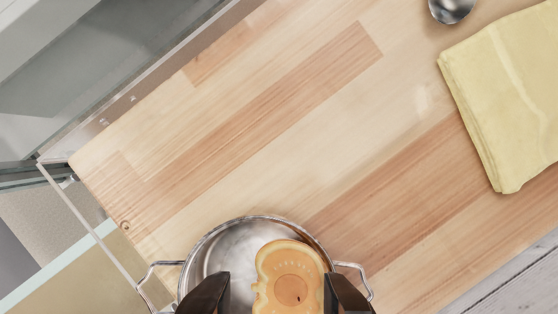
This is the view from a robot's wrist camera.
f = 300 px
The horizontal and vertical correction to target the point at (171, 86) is 3 inches left and 5 inches up.
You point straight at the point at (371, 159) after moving 3 inches right and 3 inches up.
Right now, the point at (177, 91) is 6 inches from the gripper tips.
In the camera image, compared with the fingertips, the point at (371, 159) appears higher.
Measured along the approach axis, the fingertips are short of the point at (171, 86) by 2 inches.
